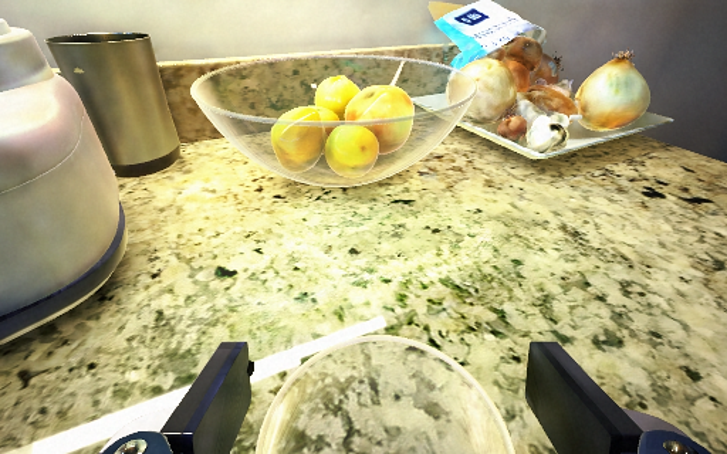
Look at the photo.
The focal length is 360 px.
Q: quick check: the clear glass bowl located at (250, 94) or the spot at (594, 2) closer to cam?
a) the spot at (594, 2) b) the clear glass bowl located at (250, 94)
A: b
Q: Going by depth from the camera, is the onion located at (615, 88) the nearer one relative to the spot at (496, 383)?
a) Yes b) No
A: b
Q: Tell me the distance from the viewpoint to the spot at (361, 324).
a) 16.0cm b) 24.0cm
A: b
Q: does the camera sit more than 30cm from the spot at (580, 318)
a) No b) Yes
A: a
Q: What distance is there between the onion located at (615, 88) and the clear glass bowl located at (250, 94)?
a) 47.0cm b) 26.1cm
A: a
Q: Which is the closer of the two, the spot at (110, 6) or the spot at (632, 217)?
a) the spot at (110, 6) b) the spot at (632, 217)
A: b
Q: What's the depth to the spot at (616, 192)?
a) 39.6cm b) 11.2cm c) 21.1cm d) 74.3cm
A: a
